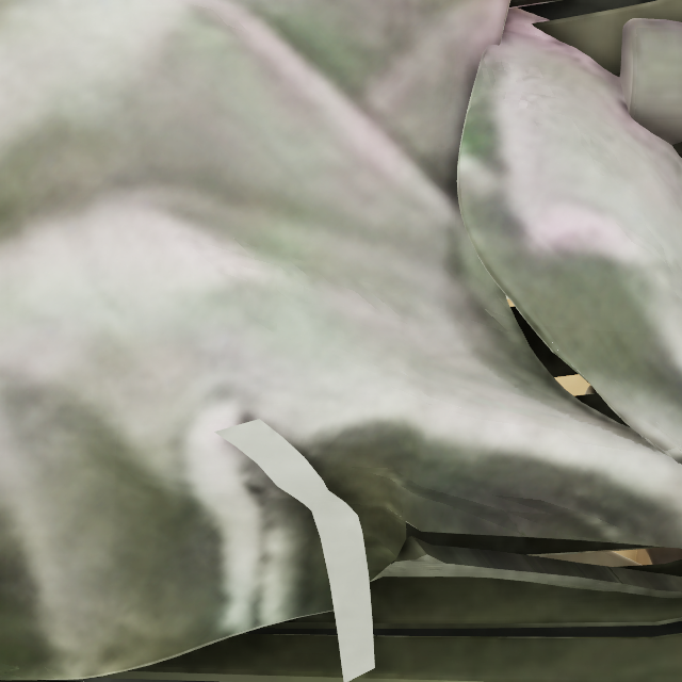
camera range to point 623,619 = 0.68m
distance from camera to point 535,377 = 0.63m
point 600,380 → point 623,619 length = 0.10m
